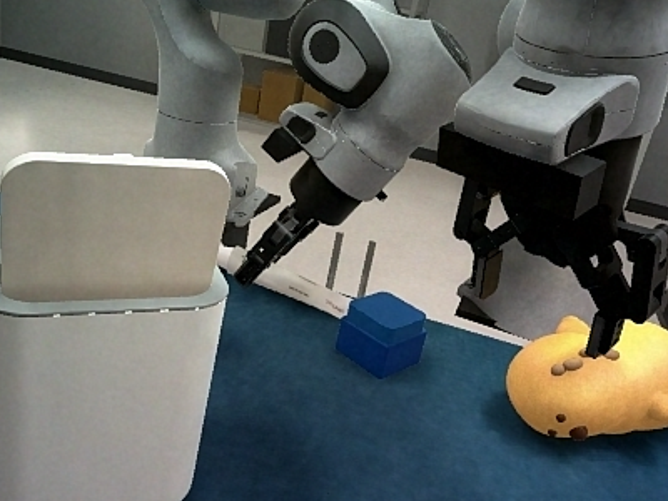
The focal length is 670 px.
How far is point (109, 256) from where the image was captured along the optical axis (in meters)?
0.365

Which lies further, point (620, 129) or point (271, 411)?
point (271, 411)

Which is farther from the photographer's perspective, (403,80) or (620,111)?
(403,80)

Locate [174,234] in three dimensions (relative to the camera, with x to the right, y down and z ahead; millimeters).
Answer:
(-89, -9, 371)

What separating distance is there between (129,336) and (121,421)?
6.0 cm

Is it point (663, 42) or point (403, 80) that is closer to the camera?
point (663, 42)

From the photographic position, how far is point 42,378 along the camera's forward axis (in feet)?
1.194

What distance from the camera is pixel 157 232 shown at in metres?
0.367

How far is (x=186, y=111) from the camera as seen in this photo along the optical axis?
2.837ft

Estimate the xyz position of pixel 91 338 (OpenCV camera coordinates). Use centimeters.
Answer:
(-13.3, 4.8, 36.5)

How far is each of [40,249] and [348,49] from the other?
1.231ft

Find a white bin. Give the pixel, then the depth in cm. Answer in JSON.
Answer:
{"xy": [64, 423], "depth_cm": 38.2}

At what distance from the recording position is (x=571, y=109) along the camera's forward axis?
334mm

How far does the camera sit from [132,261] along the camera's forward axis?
37.3 cm

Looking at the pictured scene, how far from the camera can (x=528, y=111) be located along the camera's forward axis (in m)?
0.340

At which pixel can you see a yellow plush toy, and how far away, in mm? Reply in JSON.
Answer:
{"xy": [555, 376], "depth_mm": 575}

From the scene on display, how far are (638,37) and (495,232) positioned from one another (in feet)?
0.544

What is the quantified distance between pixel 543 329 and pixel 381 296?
0.215m

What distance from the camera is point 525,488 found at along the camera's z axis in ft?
1.788

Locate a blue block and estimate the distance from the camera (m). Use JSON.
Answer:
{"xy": [373, 324], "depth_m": 0.648}
